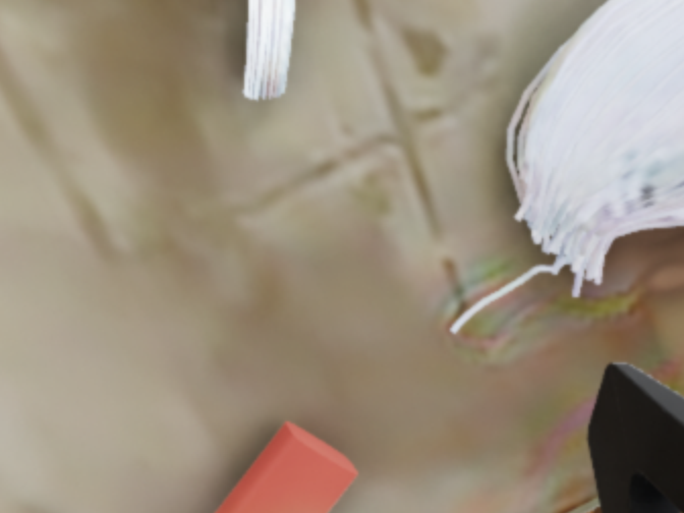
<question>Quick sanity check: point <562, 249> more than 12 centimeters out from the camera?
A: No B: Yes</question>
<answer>B</answer>
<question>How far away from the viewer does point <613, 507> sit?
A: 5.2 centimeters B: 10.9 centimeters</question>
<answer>B</answer>
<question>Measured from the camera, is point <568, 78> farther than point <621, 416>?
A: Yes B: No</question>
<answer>A</answer>
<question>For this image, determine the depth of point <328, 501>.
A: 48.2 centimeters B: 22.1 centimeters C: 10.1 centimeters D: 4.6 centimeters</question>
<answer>B</answer>
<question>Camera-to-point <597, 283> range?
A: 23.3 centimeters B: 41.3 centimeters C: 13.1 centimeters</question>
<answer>A</answer>
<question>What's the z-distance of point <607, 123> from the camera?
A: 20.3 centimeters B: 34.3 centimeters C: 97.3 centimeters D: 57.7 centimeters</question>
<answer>A</answer>
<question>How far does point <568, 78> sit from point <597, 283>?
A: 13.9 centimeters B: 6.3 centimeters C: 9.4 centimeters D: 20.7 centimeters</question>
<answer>B</answer>
